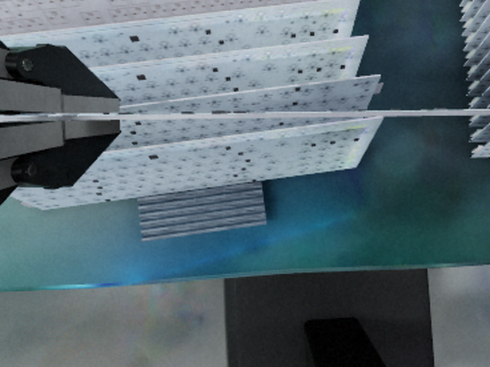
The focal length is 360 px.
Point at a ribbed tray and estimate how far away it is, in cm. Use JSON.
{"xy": [211, 210], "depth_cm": 42.5}
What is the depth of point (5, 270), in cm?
42.6
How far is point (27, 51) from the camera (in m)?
0.104
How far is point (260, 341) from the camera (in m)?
0.951
